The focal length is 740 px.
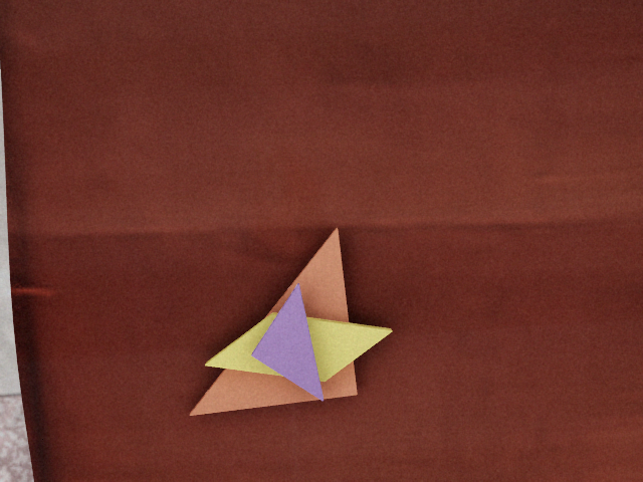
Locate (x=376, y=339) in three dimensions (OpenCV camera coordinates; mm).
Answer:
(24, 43, 325)

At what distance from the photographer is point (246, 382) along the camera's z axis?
0.33m

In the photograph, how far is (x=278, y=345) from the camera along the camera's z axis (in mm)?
319

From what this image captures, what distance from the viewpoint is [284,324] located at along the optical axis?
1.044 ft

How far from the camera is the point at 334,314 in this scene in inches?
12.92

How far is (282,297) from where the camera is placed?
32.7 cm

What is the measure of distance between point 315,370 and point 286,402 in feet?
0.08

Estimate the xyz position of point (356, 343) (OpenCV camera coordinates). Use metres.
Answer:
(0.015, 0.045, 0.325)

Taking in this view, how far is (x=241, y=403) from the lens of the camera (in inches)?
12.98

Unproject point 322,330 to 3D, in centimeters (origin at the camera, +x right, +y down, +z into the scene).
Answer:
(0.0, 3.9, 32.4)

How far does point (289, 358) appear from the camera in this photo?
1.048 feet

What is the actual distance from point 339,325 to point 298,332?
18mm

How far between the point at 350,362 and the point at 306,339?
2.2 cm

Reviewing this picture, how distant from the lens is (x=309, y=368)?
32.0 centimetres

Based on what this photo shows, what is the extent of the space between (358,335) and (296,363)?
29 mm

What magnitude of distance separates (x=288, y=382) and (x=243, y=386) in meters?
0.02

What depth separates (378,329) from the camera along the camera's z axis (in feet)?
1.06
